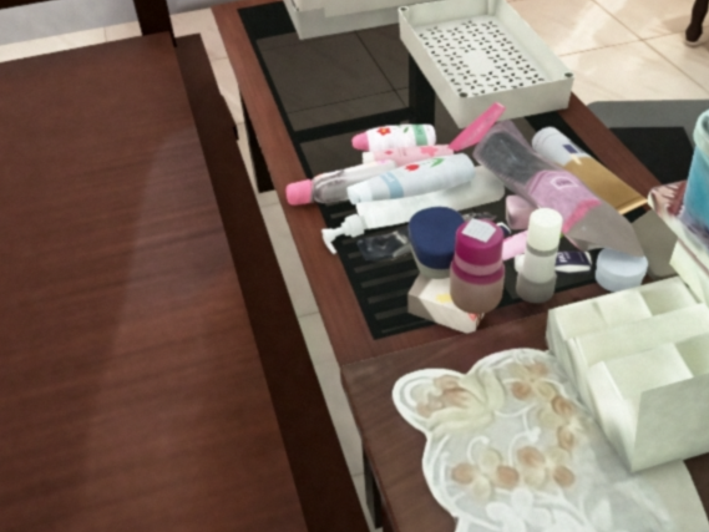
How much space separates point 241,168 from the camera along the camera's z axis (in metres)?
1.387

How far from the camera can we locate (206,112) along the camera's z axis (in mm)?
1533

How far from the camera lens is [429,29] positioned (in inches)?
55.26

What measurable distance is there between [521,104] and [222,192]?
0.522 meters

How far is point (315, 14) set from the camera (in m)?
1.407

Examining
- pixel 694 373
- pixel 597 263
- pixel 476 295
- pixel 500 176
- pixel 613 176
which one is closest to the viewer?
pixel 694 373

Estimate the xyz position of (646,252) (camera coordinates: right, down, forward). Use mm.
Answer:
(357, -16, 951)

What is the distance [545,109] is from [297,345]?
0.535 m

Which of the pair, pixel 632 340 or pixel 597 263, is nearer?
pixel 632 340

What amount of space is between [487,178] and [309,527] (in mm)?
503

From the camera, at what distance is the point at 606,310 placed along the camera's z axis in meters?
0.815

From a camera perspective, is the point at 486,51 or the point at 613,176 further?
the point at 486,51

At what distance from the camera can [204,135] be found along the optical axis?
4.836ft

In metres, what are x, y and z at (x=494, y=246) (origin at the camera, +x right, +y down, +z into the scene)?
(0.145, -0.020, 0.804)

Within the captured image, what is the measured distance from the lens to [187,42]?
175.5 cm

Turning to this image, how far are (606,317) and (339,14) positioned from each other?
2.777 ft

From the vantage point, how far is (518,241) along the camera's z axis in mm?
974
